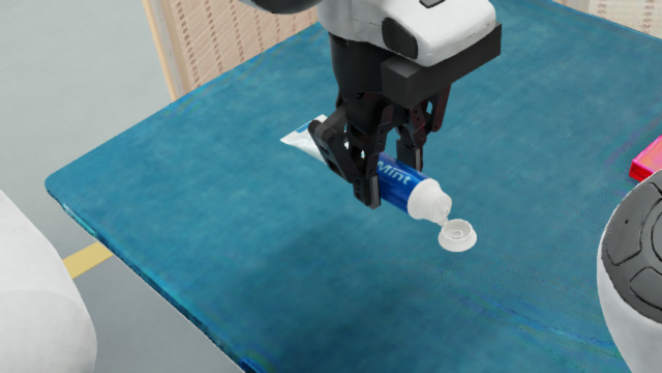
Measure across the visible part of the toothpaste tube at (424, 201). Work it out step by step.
Real size ~ 3.4 cm
Endpoints: (412, 217), (438, 184)
Apparent size = sqrt((438 - 412)**2 + (217 - 184)**2) = 42 px
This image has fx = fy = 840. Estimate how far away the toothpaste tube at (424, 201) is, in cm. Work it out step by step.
Depth = focal length * real size / apparent size = 840 * 3.4 / 42 = 68.0 cm
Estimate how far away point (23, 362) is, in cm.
33.2
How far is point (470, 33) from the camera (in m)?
0.547
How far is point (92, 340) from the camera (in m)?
0.371
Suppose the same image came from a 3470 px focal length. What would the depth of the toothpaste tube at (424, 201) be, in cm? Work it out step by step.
Depth = focal length * real size / apparent size = 3470 * 3.4 / 42 = 280.9 cm
